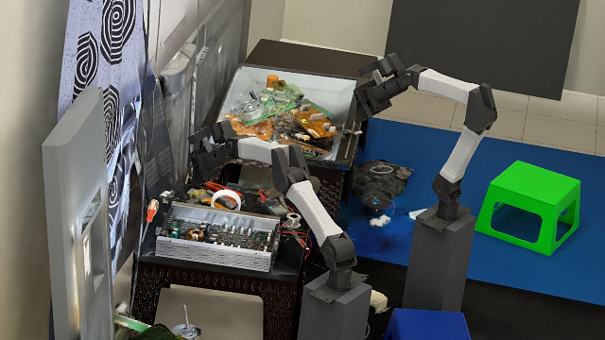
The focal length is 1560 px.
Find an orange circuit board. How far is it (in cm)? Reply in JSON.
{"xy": [306, 117], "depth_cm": 511.7}
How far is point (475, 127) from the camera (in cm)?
462.3
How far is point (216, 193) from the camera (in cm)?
462.1
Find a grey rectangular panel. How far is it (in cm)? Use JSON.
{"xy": [77, 162], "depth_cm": 373.9}
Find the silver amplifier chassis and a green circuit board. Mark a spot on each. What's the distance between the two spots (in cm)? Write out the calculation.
Silver amplifier chassis: at (211, 238), depth ~ 449.2 cm
Green circuit board: at (279, 98), depth ~ 513.8 cm
Offset across the image ~ 47.2 cm
Depth offset = 513.8 - 449.2 = 64.6 cm
Distance = sqrt(offset across the image**2 + depth offset**2) = sqrt(47.2**2 + 64.6**2) = 80.0 cm
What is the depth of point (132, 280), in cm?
444.8
